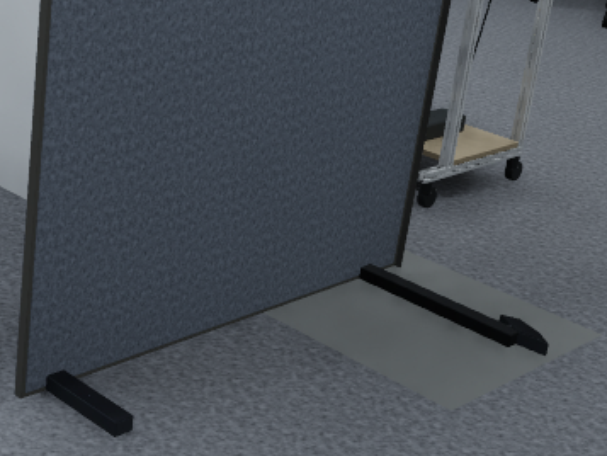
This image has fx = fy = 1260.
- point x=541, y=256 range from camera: 7.6 feet.
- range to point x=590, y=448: 5.6 feet.
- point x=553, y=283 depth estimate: 7.2 feet.
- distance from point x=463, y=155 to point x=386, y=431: 3.1 feet.
